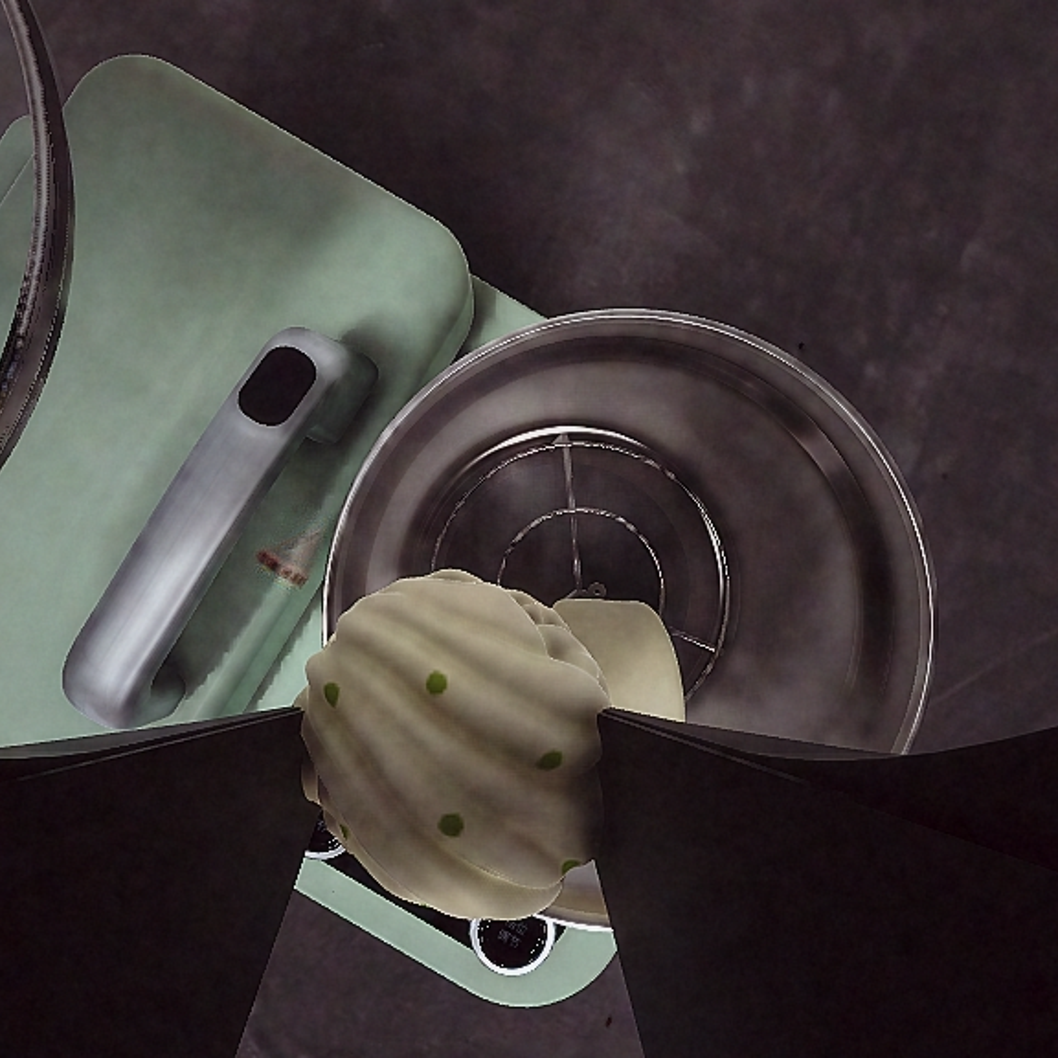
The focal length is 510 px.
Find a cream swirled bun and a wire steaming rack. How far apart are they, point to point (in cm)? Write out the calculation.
Cream swirled bun: at (476, 807), depth ≈ 7.1 cm
Wire steaming rack: at (566, 441), depth ≈ 18.5 cm
Gap in the image plane ≈ 7.7 cm
Depth gap = 18.5 - 7.1 = 11.4 cm
Straight-line distance = sqrt(gap in the image plane^2 + depth gap^2) = sqrt(7.7^2 + 11.4^2) = 13.8 cm
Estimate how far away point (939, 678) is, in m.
0.273
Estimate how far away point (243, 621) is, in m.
0.178
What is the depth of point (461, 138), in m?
0.276
